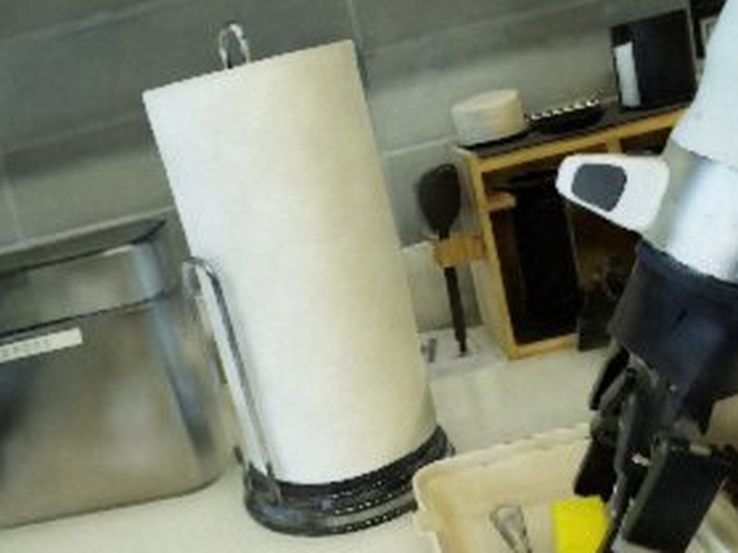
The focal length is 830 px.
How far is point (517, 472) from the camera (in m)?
0.56
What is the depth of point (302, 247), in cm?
52.9
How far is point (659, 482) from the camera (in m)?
0.37
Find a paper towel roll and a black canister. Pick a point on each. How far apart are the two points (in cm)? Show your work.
Paper towel roll: at (321, 199), depth ~ 52.6 cm
Black canister: at (654, 56), depth ~ 74.7 cm
Difference in the image plane ~ 34.4 cm
Depth difference = 74.7 - 52.6 = 22.1 cm
Total distance = sqrt(difference in the image plane**2 + depth difference**2) = sqrt(34.4**2 + 22.1**2) = 40.9 cm
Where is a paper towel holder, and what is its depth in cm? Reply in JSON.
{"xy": [281, 493], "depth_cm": 59.1}
